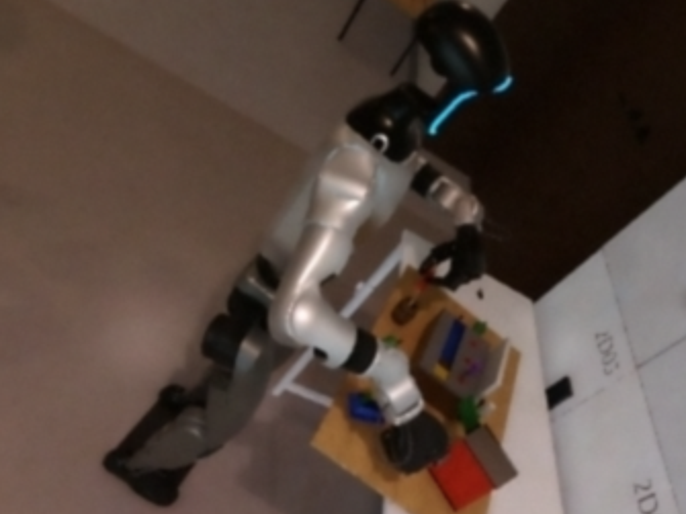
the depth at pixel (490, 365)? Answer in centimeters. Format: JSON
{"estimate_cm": 110.0}
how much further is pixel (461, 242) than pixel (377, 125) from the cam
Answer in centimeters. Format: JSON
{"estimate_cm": 23.7}
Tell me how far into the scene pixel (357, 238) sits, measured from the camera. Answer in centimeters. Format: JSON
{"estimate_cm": 90.9}
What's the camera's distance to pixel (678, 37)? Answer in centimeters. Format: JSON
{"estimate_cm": 237.5}
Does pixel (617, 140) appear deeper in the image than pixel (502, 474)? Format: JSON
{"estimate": true}
